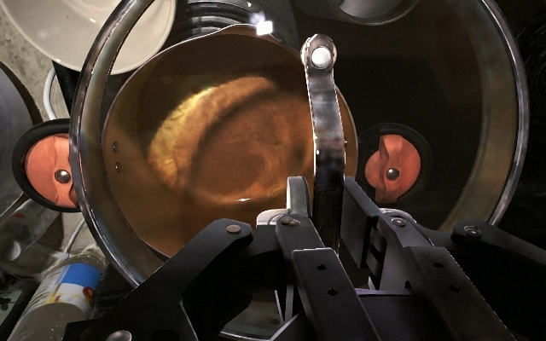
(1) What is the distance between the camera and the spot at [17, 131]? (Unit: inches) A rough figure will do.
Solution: I'd say 17in.
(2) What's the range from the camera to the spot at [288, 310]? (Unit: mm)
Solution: It's about 107mm away.
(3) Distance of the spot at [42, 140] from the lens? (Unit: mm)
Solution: 309mm from the camera.
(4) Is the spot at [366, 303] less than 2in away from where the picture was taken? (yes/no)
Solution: No.
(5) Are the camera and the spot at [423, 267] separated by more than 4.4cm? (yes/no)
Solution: Yes.
